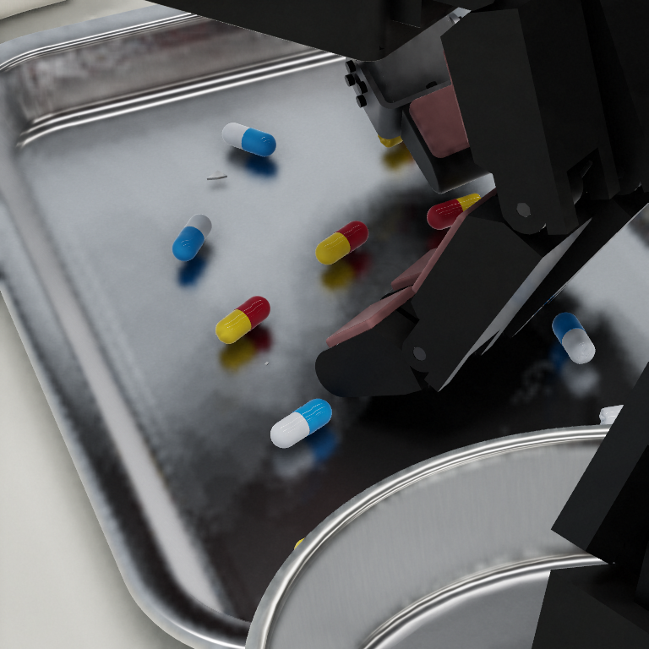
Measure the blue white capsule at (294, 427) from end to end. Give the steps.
Physical size ≈ 1.9 cm
Opposite edges: (273, 442), (329, 404)
Size in pixels = sqrt((329 - 273)^2 + (442 - 404)^2) = 68 px
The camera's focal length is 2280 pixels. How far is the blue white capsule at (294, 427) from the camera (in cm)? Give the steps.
Depth = focal length * physical size / size in pixels = 2280 * 1.9 / 68 = 63.7 cm
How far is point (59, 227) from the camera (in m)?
0.70
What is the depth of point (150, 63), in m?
0.75
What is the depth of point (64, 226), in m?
0.70
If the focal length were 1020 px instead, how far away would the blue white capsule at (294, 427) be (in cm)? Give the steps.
Depth = focal length * physical size / size in pixels = 1020 * 1.9 / 68 = 28.5 cm
